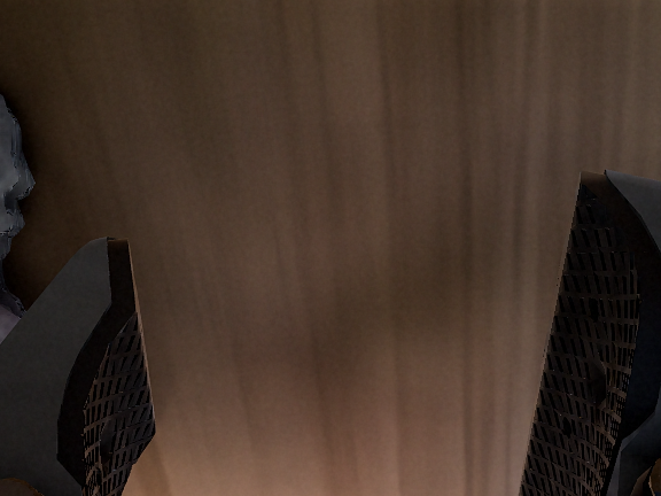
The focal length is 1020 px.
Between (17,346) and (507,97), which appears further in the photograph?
(507,97)

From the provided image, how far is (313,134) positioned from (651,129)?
0.267ft

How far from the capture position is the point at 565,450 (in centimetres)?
11.3

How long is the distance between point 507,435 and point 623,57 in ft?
0.413

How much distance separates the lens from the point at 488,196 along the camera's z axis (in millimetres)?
257

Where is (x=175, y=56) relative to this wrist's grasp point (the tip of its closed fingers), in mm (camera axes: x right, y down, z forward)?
(-38, -45, 104)

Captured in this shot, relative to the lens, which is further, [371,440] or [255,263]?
[371,440]

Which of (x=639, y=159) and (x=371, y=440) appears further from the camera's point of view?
(x=371, y=440)

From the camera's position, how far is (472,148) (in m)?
0.249

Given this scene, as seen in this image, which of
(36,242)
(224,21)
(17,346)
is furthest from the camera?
(36,242)

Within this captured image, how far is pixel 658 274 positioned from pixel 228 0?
0.523 ft

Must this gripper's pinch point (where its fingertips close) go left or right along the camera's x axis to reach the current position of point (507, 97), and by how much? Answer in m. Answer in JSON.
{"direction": "right", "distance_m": 0.040}

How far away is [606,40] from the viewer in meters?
0.231

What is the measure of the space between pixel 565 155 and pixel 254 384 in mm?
112

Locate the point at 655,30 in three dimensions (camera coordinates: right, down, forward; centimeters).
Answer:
(7.4, -4.9, 22.9)

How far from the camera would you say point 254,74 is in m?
0.238

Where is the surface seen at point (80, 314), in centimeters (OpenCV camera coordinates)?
(-2.7, 0.7, 10.9)

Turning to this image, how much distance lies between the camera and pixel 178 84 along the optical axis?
0.787 feet

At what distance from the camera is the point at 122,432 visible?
115 millimetres

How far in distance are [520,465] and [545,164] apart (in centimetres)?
11.0

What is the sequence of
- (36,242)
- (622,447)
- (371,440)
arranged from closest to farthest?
(622,447) → (36,242) → (371,440)

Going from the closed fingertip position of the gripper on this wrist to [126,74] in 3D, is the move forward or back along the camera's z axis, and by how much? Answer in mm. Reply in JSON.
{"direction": "forward", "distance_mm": 107}

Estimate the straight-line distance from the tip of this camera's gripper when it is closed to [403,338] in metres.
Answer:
0.157

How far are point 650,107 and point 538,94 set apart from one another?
2.7 cm

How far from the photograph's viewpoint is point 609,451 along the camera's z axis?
0.091 metres

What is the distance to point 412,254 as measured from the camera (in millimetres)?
268

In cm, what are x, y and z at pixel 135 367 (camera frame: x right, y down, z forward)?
(-2.2, 1.3, 11.4)
